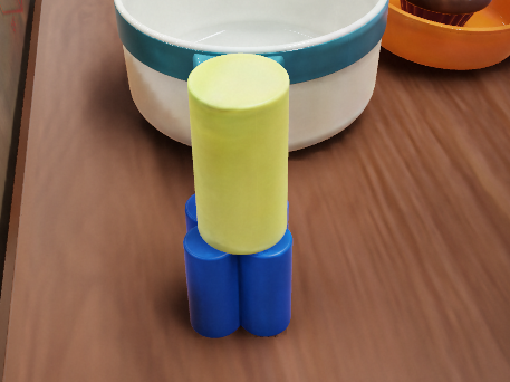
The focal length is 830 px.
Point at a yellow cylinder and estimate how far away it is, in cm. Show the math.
Location: (237, 158)
Opposite edges: (238, 53), (238, 254)
Apparent size = 254 - 53 = 201 px
True size ≈ 6.4 cm
Depth = focal length · true size / apparent size = 830 · 6.4 / 201 = 26.4 cm
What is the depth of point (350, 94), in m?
0.362
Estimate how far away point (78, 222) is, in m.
0.345
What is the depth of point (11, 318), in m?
0.306
